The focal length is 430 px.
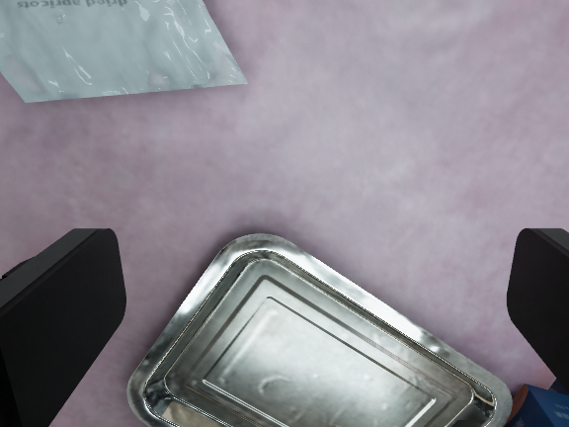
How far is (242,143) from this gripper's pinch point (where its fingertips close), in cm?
19.3

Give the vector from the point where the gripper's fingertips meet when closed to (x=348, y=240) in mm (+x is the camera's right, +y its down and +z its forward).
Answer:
(38, 9, 201)

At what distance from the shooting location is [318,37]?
258mm

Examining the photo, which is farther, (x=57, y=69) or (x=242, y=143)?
(x=242, y=143)

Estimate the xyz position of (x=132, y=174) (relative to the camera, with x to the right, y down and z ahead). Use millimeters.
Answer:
(-100, -26, 291)

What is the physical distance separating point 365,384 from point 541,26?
0.907 feet

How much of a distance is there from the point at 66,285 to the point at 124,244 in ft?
0.807

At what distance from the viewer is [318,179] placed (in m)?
0.287

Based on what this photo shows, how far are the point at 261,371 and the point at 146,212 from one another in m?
0.150

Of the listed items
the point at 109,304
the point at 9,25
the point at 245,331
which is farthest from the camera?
the point at 245,331

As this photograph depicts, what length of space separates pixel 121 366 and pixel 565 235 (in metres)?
0.338

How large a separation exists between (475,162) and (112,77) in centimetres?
22.9

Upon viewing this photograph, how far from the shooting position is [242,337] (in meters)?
0.326

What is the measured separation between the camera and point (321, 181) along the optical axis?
28.7 centimetres

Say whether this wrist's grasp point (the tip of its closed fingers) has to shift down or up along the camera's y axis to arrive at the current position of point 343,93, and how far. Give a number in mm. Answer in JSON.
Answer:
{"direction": "up", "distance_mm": 85}

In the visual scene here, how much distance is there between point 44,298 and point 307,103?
22.5cm

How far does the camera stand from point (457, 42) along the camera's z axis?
255mm

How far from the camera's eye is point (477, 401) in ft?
1.096

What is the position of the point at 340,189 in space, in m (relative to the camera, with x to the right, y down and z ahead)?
(0.038, -0.016, 0.288)

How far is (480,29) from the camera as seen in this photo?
0.253 meters

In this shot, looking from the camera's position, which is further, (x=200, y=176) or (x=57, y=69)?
(x=200, y=176)

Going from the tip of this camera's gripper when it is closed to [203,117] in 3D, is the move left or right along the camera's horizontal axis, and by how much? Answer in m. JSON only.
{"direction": "left", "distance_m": 0.059}

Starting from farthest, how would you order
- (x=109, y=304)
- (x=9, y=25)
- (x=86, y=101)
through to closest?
(x=86, y=101)
(x=9, y=25)
(x=109, y=304)

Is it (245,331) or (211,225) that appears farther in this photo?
(245,331)

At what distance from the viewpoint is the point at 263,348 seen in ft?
1.079

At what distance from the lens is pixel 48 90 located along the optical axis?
0.245 metres

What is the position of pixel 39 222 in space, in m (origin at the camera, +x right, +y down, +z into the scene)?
(-0.169, 0.006, 0.305)
